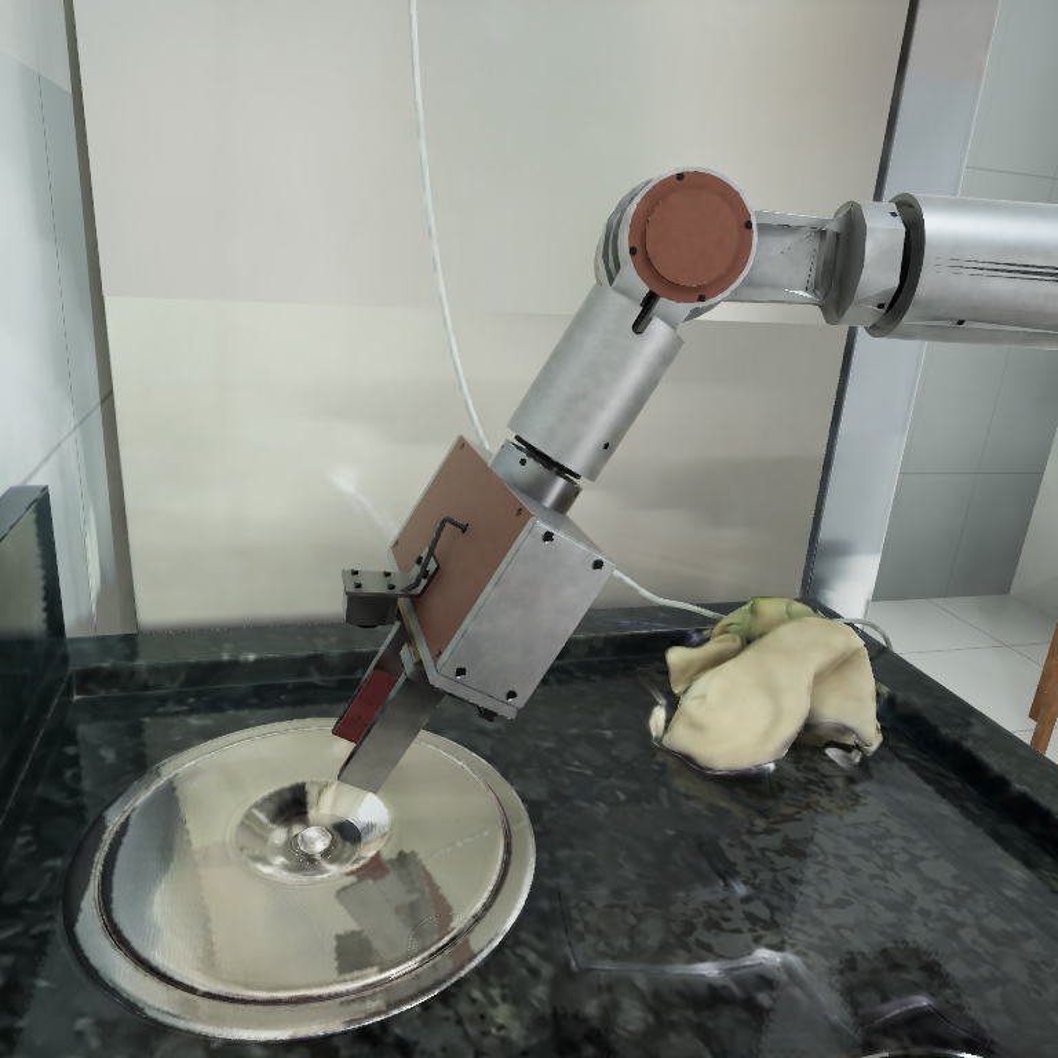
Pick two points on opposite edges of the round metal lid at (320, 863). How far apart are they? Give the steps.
Real size ~ 19.6 cm
Edge pixels: (100, 900), (505, 832)
Size in the image = sqrt((505 - 100)**2 + (900 - 832)**2) = 411 px
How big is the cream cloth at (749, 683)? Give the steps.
Real size ~ 13.1 cm
Edge pixels: (673, 692), (871, 669)
Size in the image = sqrt((871 - 673)**2 + (692 - 669)**2) = 199 px
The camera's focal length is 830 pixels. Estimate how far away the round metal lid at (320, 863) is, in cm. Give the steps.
Distance from the camera = focal length * real size / size in the image = 830 * 19.6 / 411 = 39.6 cm
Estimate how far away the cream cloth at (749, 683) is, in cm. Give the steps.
Distance from the camera = focal length * real size / size in the image = 830 * 13.1 / 199 = 54.6 cm
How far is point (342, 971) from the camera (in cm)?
35.7
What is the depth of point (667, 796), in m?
0.498
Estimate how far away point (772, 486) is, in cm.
81.5
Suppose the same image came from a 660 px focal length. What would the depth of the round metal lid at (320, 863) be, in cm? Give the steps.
Distance from the camera = focal length * real size / size in the image = 660 * 19.6 / 411 = 31.5 cm
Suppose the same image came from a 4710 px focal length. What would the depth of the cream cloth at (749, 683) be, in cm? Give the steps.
Distance from the camera = focal length * real size / size in the image = 4710 * 13.1 / 199 = 310.1 cm
